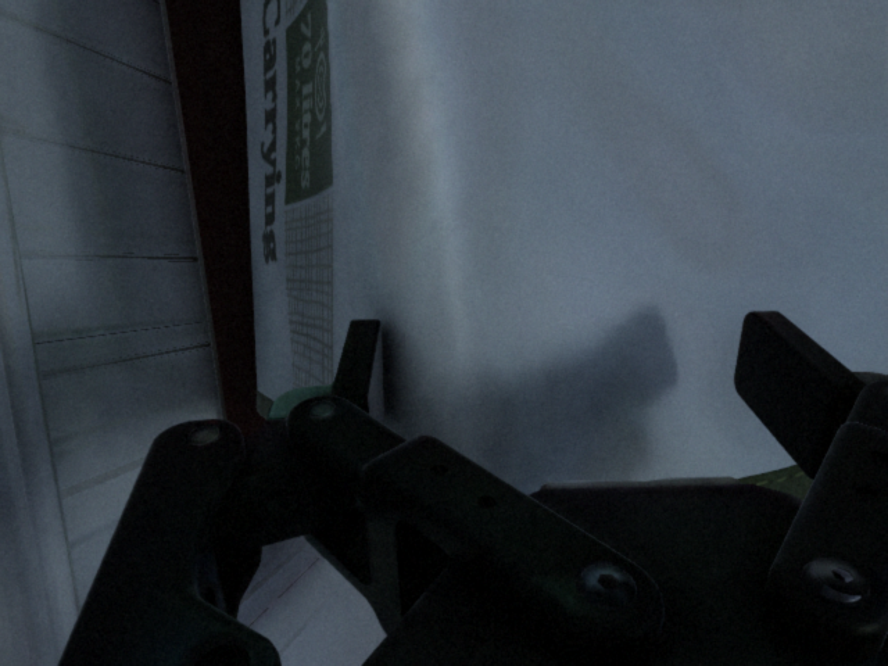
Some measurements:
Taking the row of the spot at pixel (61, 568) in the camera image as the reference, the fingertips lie above it.
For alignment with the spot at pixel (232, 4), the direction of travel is left.
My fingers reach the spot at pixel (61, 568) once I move 18 cm left, 13 cm down and 5 cm forward.
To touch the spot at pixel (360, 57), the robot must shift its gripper 5 cm left, 6 cm up and 1 cm forward.
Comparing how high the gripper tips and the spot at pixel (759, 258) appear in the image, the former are lower.
